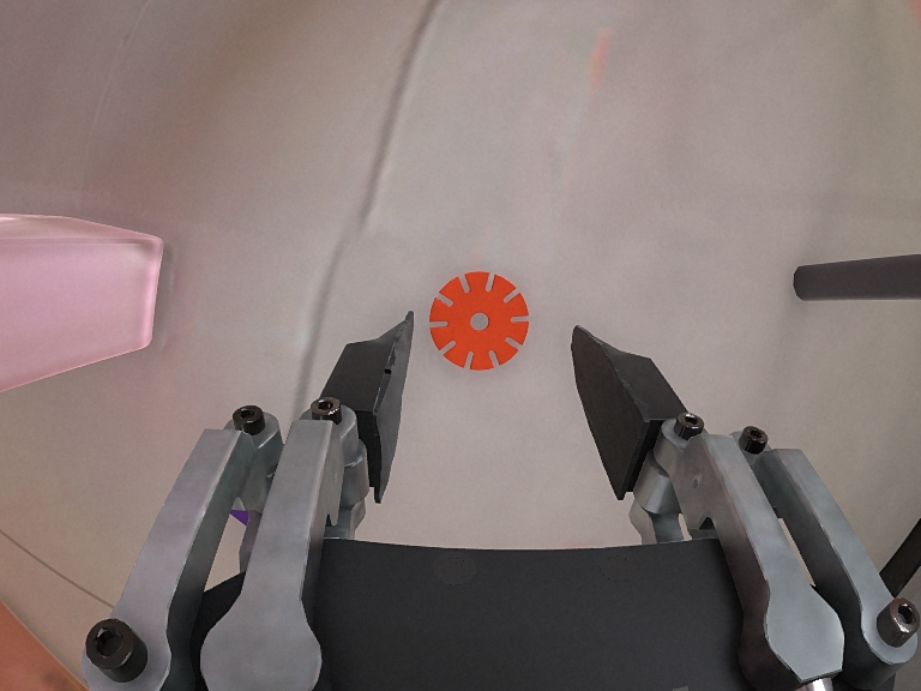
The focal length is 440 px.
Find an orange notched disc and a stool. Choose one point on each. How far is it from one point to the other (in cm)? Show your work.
Orange notched disc: at (452, 313), depth ≈ 14.3 cm
Stool: at (837, 282), depth ≈ 12.2 cm
Gap in the image plane ≈ 14.7 cm
Depth gap = 14.3 − 12.2 = 2.1 cm
Straight-line distance = √(gap in the image plane² + depth gap²) = √(14.7² + 2.1²) = 14.8 cm
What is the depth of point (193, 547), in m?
0.037
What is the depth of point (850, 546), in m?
0.036
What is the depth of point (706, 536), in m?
0.071
